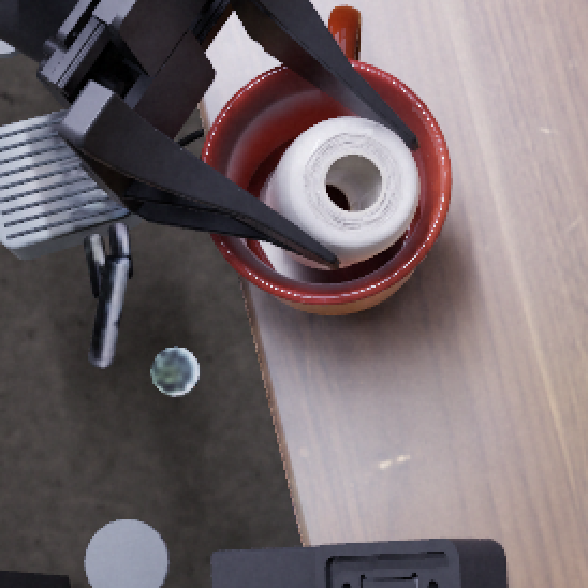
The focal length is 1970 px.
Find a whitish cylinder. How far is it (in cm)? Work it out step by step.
Location: (385, 215)
Edges: (296, 139), (405, 232)
Apparent span = √((405 − 296)² + (232 − 139)²) = 143 px
True span ≈ 5.0 cm
Depth = focal length × true span ÷ apparent span = 1970 × 5.0 ÷ 143 = 68.9 cm
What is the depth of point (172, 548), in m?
1.638
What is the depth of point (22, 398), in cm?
167.6
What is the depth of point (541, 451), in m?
0.781
